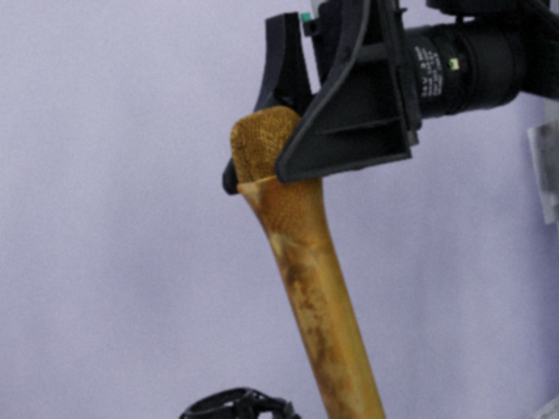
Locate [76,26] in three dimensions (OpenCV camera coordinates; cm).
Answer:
(-14.9, -13.4, 109.6)

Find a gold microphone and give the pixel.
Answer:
(335,379)

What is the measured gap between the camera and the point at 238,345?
126.1 centimetres

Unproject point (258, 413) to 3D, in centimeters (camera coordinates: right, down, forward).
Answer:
(-1.5, 15.0, 109.7)

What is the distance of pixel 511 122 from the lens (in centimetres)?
143.0

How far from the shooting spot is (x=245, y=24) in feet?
3.928

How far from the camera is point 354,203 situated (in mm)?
1316

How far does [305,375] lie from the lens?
1320 millimetres

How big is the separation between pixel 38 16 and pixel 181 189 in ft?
0.634

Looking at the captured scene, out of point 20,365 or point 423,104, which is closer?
point 423,104

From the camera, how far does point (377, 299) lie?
136.0 centimetres

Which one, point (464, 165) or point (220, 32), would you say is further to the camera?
point (464, 165)

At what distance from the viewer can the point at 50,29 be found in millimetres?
1082

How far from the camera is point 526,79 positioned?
0.951 metres

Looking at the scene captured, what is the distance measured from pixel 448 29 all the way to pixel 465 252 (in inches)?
21.07

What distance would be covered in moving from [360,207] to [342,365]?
1.608 ft

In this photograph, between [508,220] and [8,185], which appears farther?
[508,220]

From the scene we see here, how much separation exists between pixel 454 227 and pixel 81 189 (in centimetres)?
42.3
